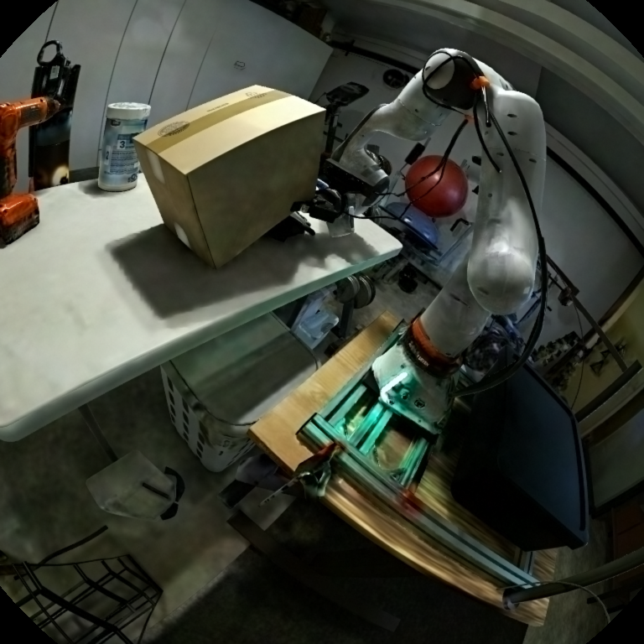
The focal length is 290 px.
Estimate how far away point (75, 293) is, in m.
0.31
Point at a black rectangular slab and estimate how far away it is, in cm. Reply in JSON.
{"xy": [534, 502], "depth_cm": 32.2}
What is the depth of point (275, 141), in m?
0.37
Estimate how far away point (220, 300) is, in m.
0.44
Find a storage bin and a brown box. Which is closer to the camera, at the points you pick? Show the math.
Storage bin: at (313, 329), depth ≈ 152.7 cm
Brown box: at (192, 171), depth ≈ 29.5 cm
Compare the depths: 29.5 < 152.7
Closer to the camera: brown box
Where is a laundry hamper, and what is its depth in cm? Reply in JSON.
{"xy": [231, 439], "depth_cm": 65.2}
